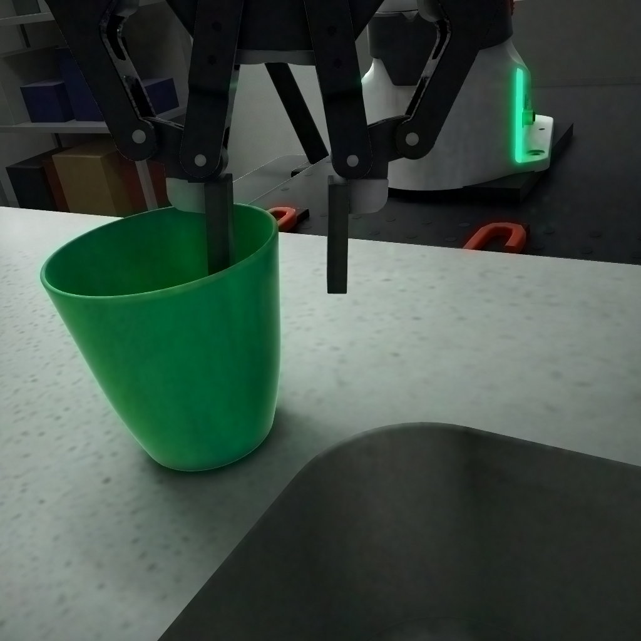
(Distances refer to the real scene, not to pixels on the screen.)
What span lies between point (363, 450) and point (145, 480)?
8.0cm

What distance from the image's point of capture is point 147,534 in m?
0.22

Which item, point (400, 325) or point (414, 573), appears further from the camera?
point (400, 325)

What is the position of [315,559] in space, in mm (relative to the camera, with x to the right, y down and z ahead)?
(-2, 89, 253)

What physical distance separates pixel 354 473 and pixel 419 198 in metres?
0.38

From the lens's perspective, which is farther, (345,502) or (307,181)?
(307,181)

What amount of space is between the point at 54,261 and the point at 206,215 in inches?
2.24

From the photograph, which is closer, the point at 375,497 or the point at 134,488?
the point at 134,488

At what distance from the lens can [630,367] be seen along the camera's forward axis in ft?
0.87

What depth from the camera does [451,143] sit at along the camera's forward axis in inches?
22.15

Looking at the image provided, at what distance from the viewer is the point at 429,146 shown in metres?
0.21

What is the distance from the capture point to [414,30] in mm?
530

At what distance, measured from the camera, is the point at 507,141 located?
0.57m

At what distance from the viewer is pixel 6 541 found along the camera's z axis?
22.7cm

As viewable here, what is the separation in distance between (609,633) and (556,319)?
127 millimetres

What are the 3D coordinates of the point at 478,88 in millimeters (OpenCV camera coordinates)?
(128, -187, 549)

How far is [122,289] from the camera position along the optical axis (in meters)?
0.26
